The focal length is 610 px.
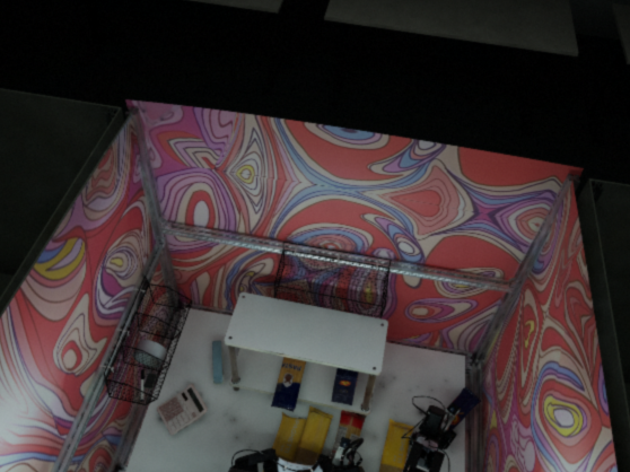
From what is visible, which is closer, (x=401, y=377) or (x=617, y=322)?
(x=617, y=322)

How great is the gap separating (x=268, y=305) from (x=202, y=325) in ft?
1.484

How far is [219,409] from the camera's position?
7.044 feet

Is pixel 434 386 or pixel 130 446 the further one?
pixel 434 386

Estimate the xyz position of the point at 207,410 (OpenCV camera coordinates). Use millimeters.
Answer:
(-366, 593, 2104)

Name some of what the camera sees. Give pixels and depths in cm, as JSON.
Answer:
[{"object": "yellow pasta bag", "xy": [292, 430], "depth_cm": 208.2}, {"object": "pink desk calculator", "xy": [174, 414], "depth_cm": 210.9}]

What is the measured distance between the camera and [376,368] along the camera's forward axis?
1.888 m

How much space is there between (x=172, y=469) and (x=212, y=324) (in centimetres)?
55.1

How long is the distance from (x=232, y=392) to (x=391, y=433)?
1.878 feet

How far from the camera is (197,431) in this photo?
209.2cm

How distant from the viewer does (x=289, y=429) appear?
6.835 ft

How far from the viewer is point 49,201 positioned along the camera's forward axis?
2.102 metres

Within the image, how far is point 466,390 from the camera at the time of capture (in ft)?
7.244

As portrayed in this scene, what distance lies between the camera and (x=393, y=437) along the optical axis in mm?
2080

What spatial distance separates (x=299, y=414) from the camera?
2.147 metres

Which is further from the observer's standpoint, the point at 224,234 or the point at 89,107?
the point at 224,234

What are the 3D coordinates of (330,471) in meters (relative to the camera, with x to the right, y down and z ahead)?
(0.045, 0.686, 1.802)

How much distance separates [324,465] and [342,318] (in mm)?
451
